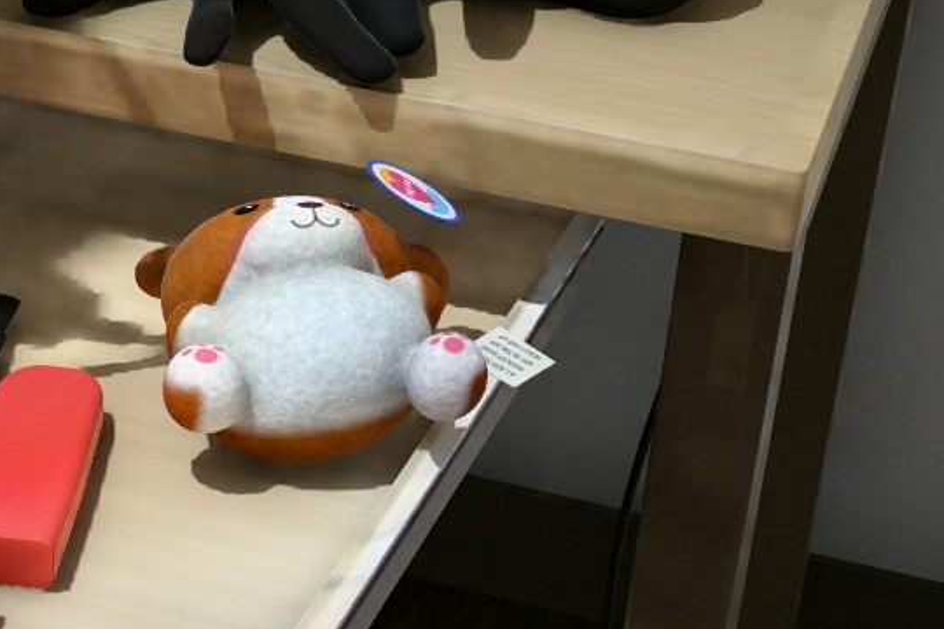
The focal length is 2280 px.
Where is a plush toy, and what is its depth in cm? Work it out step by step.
Pixel: (324, 332)
Edges: (299, 195), (378, 440)
Apparent span = sqrt((378 - 299)^2 + (440 - 195)^2) = 257 px
Physical span: about 8.4 cm
Depth = focal length * physical span / apparent span = 2280 * 8.4 / 257 = 74.5 cm
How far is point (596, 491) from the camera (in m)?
1.78
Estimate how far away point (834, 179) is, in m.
1.54
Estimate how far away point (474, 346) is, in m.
0.71
